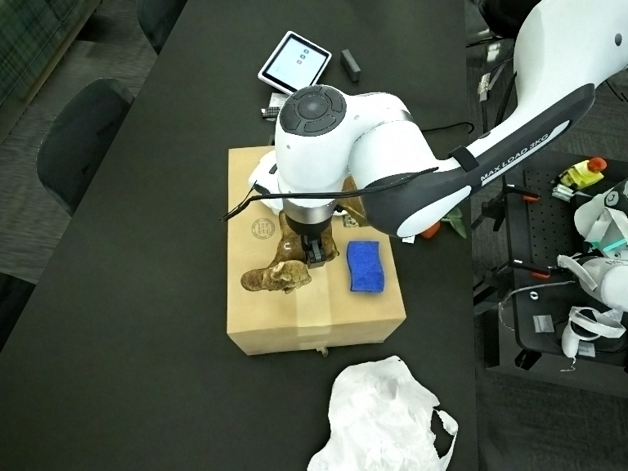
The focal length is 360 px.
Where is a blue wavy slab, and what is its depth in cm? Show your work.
Pixel: (367, 266)
Edge pixels: (365, 241), (365, 291)
Apparent span = 291 - 241 = 50 px
Actual span ~ 11.0 cm
Distance from the camera = focal length * actual span / apparent span = 360 * 11.0 / 50 = 79.2 cm
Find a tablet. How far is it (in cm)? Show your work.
Pixel: (284, 67)
Edge pixels: (272, 53), (317, 80)
Apparent span = sqrt((317 - 272)**2 + (80 - 53)**2) = 52 px
Actual span ~ 19.3 cm
Distance from the camera = focal length * actual span / apparent span = 360 * 19.3 / 52 = 133.6 cm
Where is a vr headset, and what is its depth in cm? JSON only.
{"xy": [612, 276], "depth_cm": 66.6}
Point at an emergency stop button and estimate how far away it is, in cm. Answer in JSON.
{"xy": [592, 168], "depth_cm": 90.4}
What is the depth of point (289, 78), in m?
1.308
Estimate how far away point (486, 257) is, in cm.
187.6
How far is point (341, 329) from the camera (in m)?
0.759
